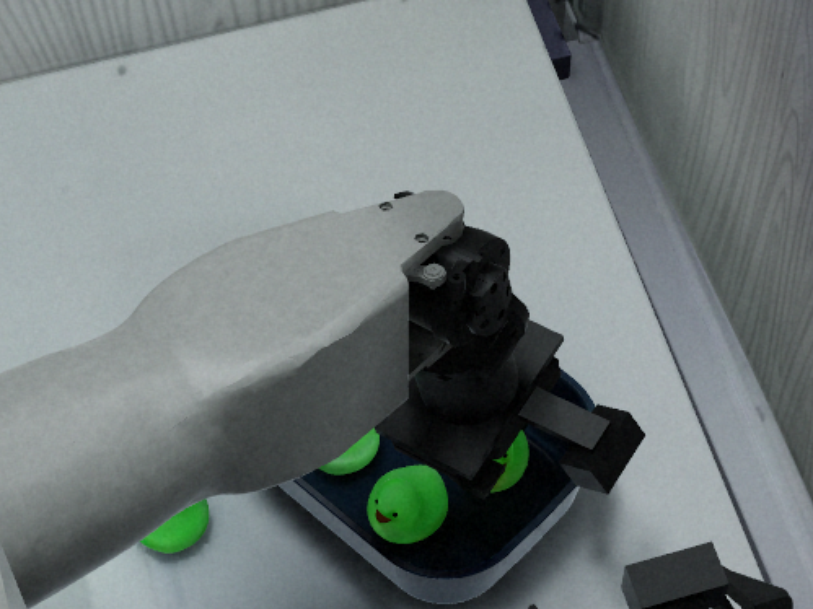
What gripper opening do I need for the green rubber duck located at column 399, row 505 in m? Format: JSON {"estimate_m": 0.05}
